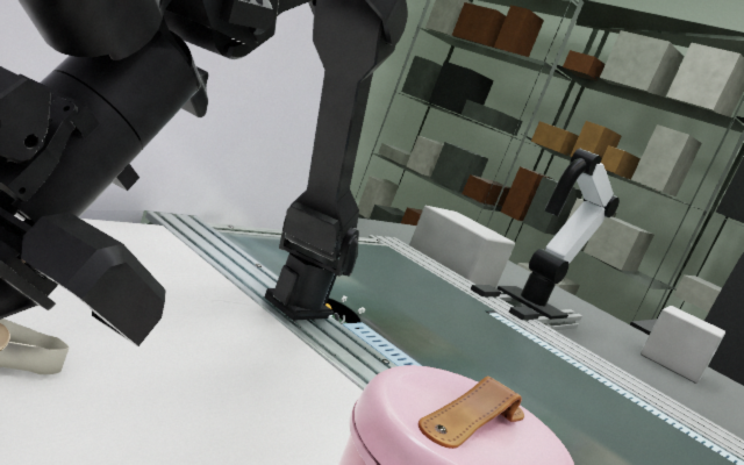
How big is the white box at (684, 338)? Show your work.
Actual size ≈ 13.1 cm
Opposite edges: (668, 369), (696, 317)
Size in pixels = √((696 − 668)² + (369 − 317)²) = 59 px
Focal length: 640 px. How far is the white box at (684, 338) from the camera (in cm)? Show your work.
Distance = focal length × actual size / size in pixels = 640 × 13.1 / 59 = 142.1 cm
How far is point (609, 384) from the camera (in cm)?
100.1
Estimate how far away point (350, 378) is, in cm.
68.2
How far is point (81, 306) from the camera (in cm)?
61.7
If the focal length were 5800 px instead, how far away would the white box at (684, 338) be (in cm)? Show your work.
Distance = focal length × actual size / size in pixels = 5800 × 13.1 / 59 = 1287.8 cm
